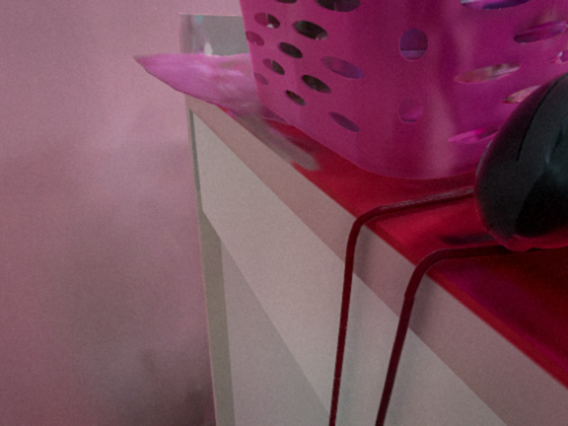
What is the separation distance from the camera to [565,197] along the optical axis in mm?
101

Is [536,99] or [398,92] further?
[398,92]

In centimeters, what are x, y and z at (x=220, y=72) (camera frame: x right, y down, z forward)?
(-5.7, -12.9, 39.0)

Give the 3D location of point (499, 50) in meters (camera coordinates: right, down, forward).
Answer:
(0.087, -0.065, 0.162)

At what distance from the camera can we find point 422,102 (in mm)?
169

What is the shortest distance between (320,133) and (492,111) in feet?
0.29

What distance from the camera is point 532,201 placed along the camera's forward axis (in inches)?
4.02

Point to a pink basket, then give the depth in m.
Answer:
[489,45], 0.159 m

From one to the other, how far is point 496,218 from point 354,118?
0.320ft

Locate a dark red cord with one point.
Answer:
[458, 254]

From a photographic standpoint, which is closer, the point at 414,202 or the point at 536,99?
the point at 536,99

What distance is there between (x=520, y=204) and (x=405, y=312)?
0.196ft

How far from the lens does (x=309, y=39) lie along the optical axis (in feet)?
0.69

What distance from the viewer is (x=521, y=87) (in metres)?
0.18

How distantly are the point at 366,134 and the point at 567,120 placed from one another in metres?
0.10

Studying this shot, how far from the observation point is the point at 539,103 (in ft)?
0.37

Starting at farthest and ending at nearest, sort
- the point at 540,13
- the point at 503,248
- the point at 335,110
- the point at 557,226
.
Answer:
the point at 335,110, the point at 540,13, the point at 503,248, the point at 557,226

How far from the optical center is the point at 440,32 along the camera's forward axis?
6.01 inches

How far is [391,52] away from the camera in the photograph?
0.534 ft
